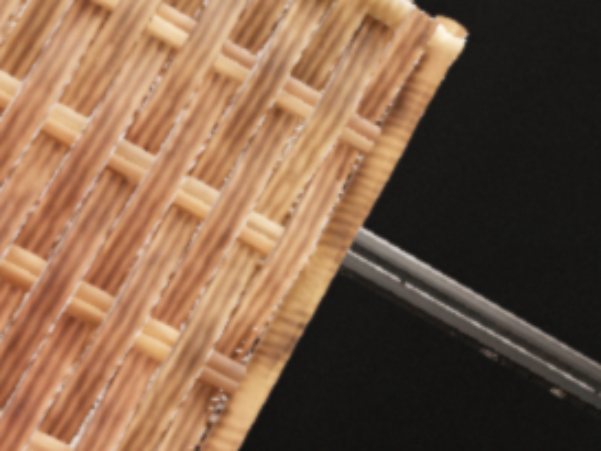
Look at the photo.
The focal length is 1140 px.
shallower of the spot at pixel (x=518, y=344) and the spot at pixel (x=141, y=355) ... the spot at pixel (x=141, y=355)
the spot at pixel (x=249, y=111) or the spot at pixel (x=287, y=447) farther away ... the spot at pixel (x=287, y=447)
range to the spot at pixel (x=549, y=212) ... 1.42 meters
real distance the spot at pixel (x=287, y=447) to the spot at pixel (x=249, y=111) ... 1.15 meters
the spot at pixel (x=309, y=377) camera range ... 1.32 meters
